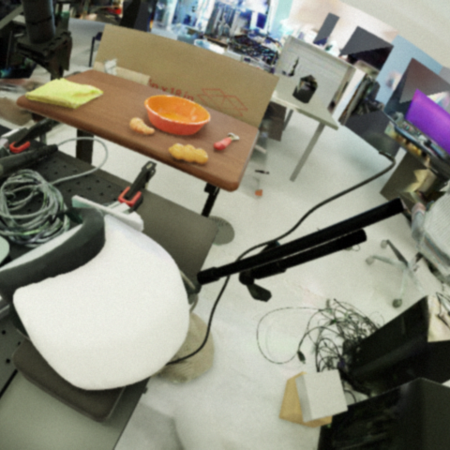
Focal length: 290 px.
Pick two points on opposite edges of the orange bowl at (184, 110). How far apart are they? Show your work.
Physical span ≈ 13.8 cm
Opposite edges: (146, 108), (205, 122)
Apparent span = √((205 - 146)² + (122 - 108)²) = 61 px
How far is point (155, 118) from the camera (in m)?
0.63
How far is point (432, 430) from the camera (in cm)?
45.2
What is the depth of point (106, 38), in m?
0.81
